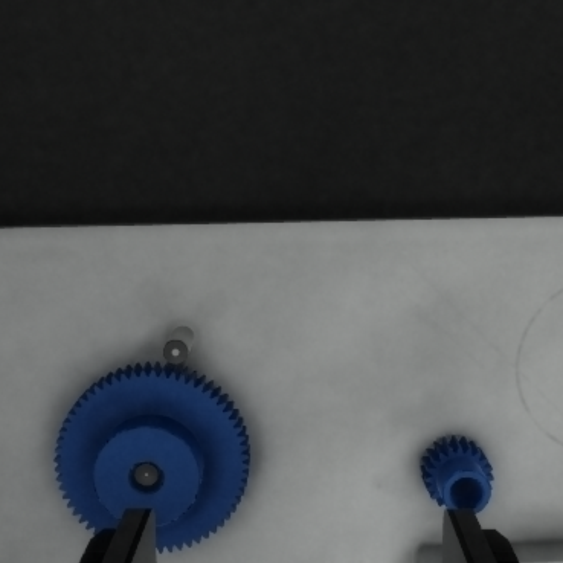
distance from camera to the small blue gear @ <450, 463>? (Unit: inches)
approx. 10.3 in

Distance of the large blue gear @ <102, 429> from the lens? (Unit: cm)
approx. 26.4 cm

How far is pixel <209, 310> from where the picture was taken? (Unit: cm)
approx. 26.7 cm

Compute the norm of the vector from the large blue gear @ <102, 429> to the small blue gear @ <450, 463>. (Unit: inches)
approx. 4.4 in

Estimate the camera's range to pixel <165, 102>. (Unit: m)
approx. 0.261 m

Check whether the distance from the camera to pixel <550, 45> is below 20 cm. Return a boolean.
false

